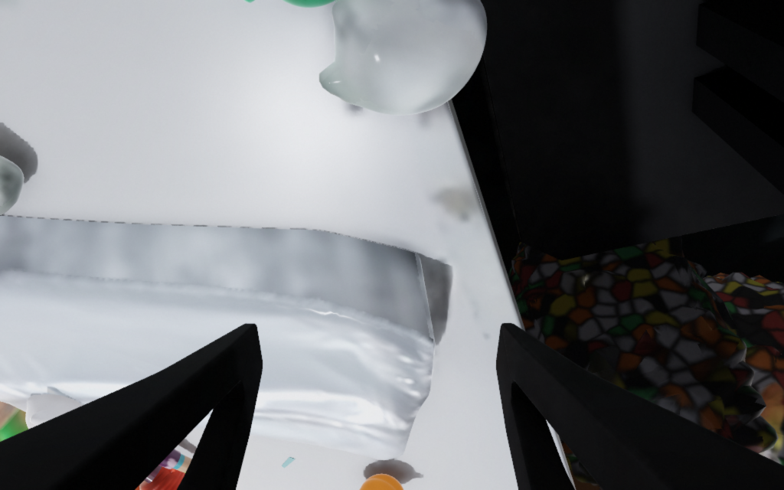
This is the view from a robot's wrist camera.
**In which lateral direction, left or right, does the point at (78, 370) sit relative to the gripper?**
left

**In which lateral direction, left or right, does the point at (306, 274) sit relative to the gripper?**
left

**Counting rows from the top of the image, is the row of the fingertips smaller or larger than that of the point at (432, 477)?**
smaller

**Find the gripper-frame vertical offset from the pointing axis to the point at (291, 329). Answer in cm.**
4.2 down

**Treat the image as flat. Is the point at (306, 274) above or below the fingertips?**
above

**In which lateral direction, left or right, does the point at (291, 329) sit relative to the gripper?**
left

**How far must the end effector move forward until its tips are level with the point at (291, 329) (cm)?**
6.2

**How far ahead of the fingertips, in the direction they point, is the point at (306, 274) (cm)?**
6.4

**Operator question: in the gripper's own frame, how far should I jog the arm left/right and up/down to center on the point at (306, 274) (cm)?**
3.0 to the left, then 1.8 down

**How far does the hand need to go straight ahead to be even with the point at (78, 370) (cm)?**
8.4

